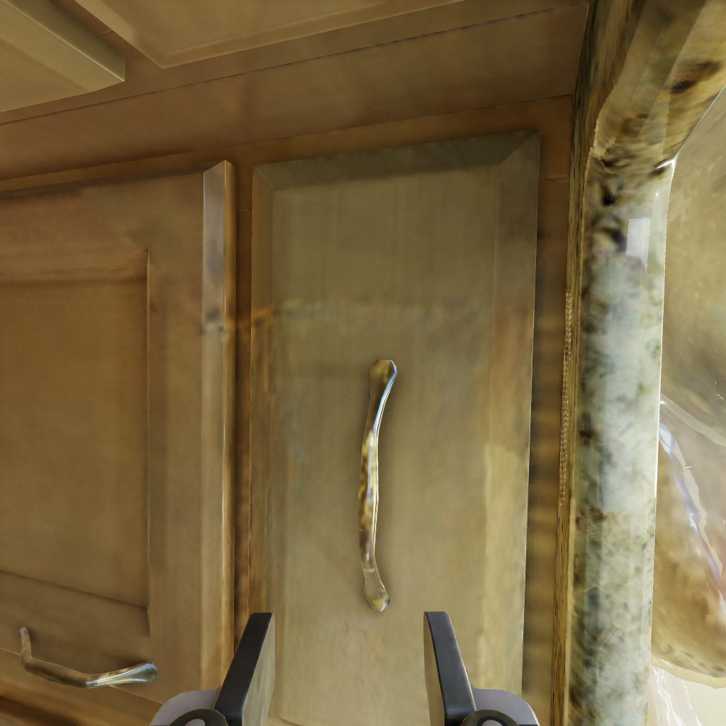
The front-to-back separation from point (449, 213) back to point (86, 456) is 0.090 m.
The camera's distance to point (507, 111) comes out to 0.226 m.
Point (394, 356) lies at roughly 0.231 m from the camera.
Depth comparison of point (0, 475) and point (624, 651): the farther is point (0, 475).
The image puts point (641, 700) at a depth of 0.185 m.
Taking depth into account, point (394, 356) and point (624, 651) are 0.155 m apart.
